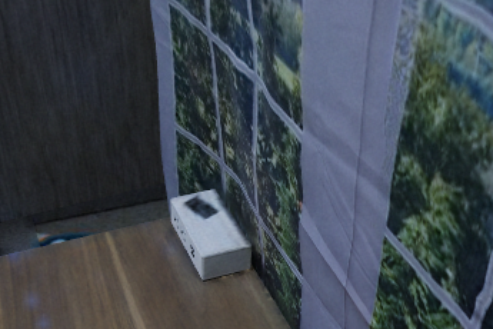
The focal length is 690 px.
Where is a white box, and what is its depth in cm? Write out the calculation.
Pixel: (207, 229)
Edge pixels: (185, 247), (235, 220)
Apparent size = √((235 − 185)² + (247 − 220)²) = 57 px
Physical size ≈ 8.1 cm
Distance from the camera = focal length × physical size ÷ apparent size = 690 × 8.1 ÷ 57 = 98.1 cm
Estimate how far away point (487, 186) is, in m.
0.427
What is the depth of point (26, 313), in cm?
91.2
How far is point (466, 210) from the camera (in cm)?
45.3
